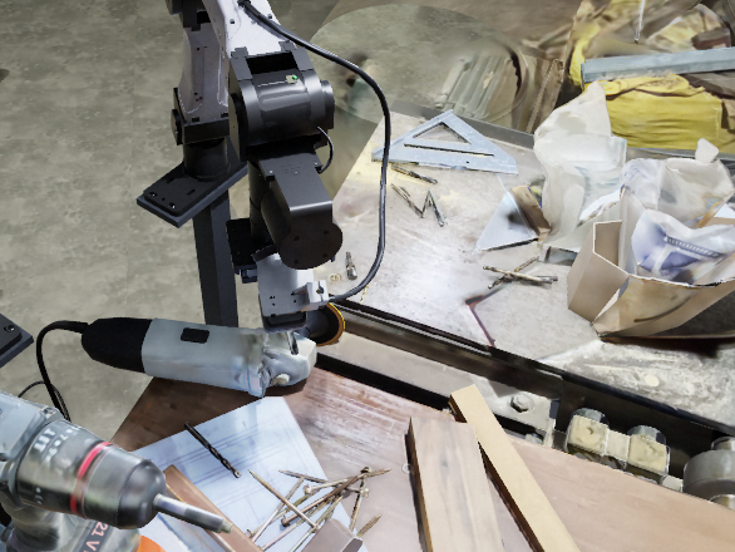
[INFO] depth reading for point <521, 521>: 83 centimeters
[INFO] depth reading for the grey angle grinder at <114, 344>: 89 centimeters
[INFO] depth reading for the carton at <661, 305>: 96 centimeters
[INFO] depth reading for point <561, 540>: 81 centimeters
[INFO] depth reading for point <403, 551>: 81 centimeters
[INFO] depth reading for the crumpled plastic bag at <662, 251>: 93 centimeters
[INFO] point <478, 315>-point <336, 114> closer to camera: point <478, 315>
